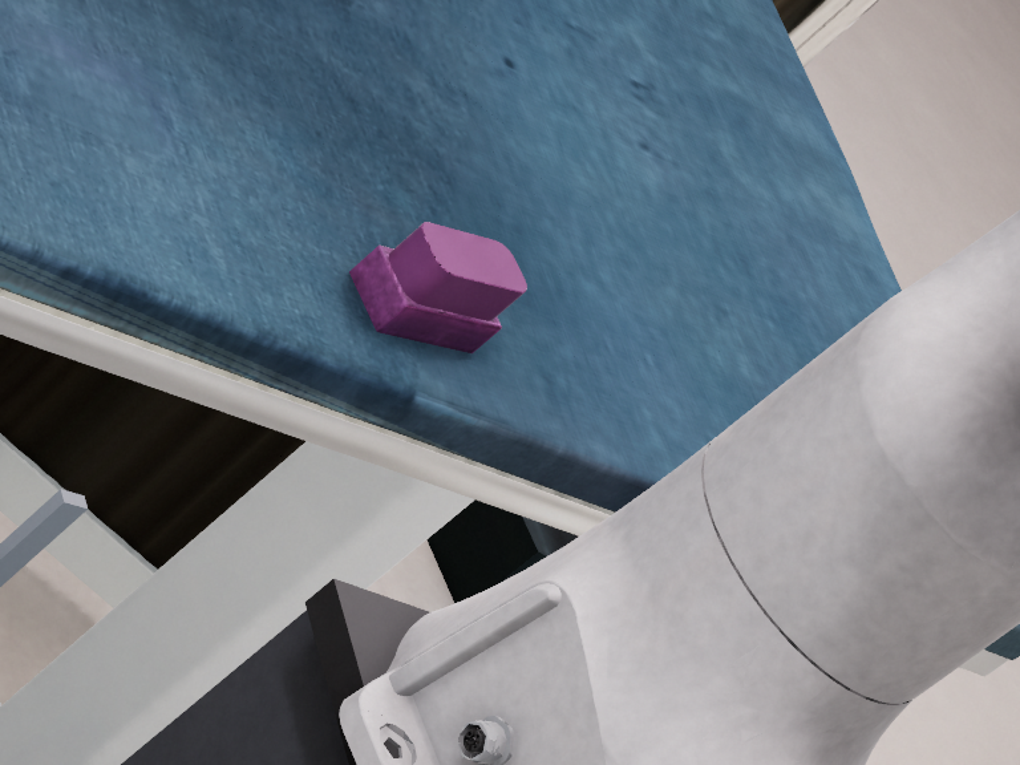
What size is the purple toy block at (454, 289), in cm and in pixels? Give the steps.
True span ≈ 6.6 cm
Opposite edges: (357, 265), (511, 304)
Span in pixels = √((511 - 357)² + (304 - 265)²) = 159 px
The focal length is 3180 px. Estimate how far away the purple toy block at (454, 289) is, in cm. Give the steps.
Depth = focal length × true span / span in pixels = 3180 × 6.6 / 159 = 132.0 cm
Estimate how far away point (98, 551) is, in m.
2.241
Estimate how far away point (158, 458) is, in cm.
220.5
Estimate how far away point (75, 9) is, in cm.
125.1
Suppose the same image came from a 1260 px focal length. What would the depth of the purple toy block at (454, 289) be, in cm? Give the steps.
Depth = focal length × true span / span in pixels = 1260 × 6.6 / 159 = 52.3 cm
